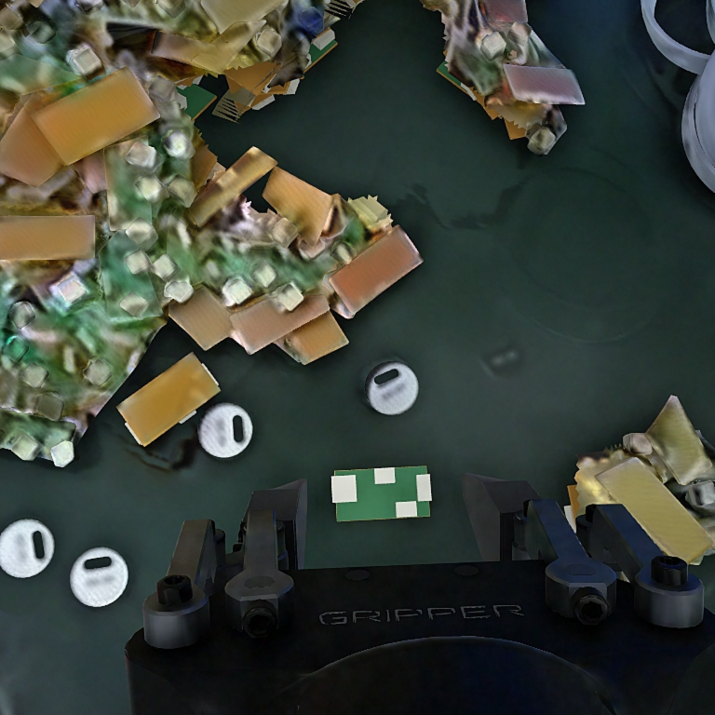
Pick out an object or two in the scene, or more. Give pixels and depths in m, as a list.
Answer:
- loose orange circuit board [192, 377]: 0.239 m
- small green circuit board [352, 492]: 0.233 m

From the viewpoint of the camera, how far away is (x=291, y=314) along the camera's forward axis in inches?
9.45

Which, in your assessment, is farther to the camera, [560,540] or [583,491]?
[583,491]

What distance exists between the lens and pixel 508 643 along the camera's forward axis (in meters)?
0.091

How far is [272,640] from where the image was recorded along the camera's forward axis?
0.382 ft

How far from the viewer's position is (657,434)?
8.90 inches

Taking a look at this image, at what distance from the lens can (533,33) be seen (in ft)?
0.885

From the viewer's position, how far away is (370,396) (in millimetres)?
242

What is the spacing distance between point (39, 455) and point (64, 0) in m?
0.140

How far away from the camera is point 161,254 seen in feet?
0.763

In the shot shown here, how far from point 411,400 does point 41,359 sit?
0.115 metres

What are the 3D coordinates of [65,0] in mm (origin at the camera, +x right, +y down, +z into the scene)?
(-89, -109, 230)

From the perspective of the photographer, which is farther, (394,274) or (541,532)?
(394,274)

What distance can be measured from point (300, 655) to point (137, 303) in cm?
14.3

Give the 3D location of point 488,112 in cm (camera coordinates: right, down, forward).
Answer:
(4.4, -8.3, 25.5)

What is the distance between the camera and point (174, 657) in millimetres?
112

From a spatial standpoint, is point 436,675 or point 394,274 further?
point 394,274
